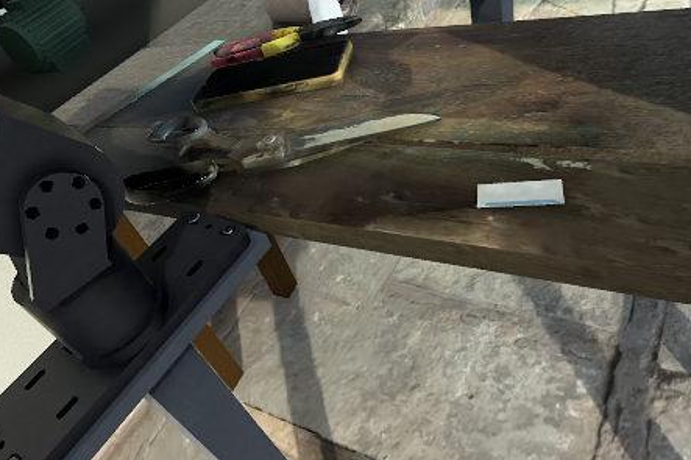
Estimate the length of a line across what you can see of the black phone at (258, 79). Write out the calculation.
Real size ≈ 17.2 cm
Edge pixels: (196, 92), (349, 61)
Apparent size = √((349 − 196)² + (92 − 61)²) = 156 px
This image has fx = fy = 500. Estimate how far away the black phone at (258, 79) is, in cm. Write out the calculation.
Distance = focal length × real size / apparent size = 500 × 17.2 / 156 = 55.1 cm
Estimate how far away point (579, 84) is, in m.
0.382
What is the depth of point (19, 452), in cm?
27.5
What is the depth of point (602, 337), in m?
0.763
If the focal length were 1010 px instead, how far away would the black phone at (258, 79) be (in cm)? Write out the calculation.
Distance = focal length × real size / apparent size = 1010 × 17.2 / 156 = 111.4 cm
